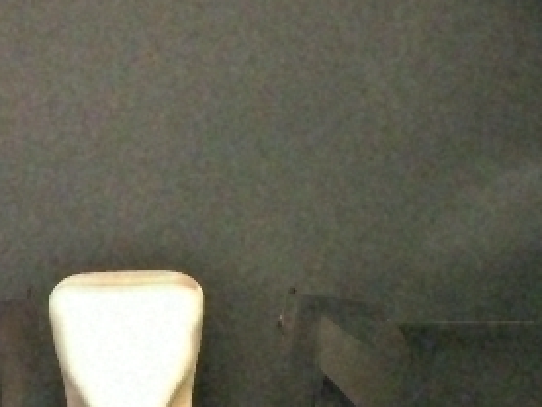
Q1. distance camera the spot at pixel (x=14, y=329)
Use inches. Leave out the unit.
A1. 6.9

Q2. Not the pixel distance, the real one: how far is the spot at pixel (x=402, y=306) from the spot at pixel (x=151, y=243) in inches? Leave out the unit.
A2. 2.2

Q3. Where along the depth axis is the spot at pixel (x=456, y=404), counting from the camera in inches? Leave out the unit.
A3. 4.6

